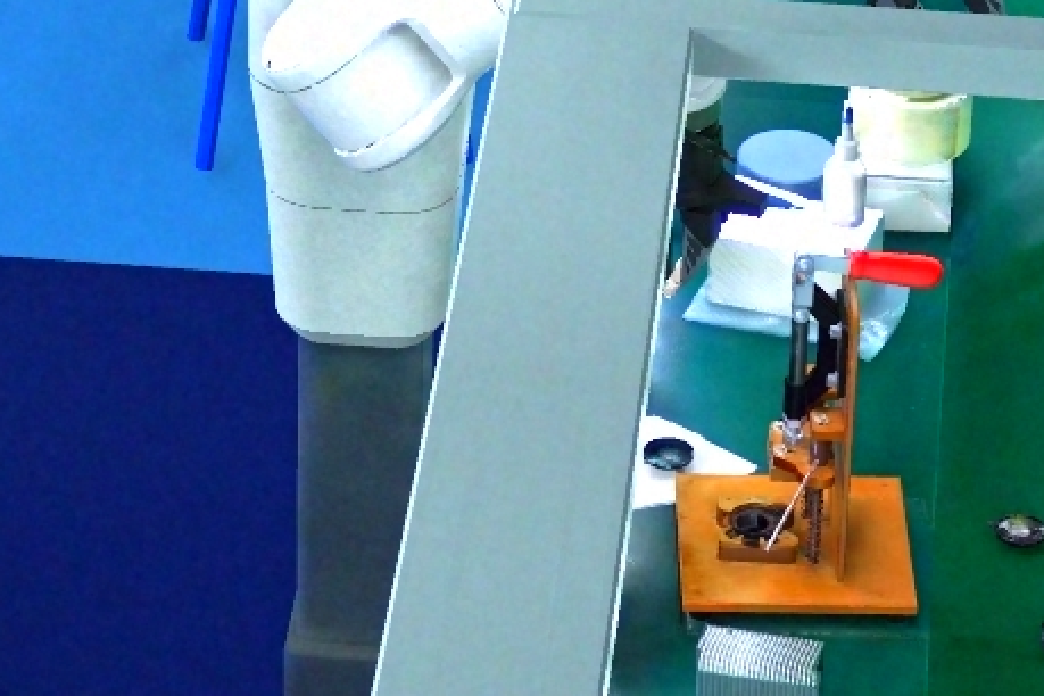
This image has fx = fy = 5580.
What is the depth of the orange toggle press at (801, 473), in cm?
451.6
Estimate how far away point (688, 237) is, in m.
4.381
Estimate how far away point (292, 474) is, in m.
5.860
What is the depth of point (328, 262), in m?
4.323
